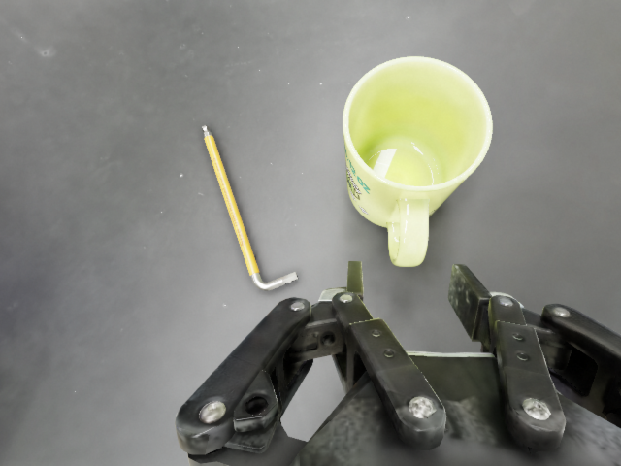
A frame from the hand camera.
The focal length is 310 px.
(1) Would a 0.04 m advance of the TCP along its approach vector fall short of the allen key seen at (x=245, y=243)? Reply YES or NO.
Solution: YES
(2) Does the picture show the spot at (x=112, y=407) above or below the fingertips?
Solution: below
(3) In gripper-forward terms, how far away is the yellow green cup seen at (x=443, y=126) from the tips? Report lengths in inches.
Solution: roughly 3.5 in
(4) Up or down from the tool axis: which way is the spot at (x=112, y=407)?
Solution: down
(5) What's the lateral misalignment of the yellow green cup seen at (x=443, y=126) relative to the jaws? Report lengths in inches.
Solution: 1.5 in right
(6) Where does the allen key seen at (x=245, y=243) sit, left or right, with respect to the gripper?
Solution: left
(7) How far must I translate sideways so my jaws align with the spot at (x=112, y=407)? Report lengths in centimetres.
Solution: 20.9 cm left
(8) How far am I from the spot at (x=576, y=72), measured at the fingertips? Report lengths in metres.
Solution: roughly 0.285 m
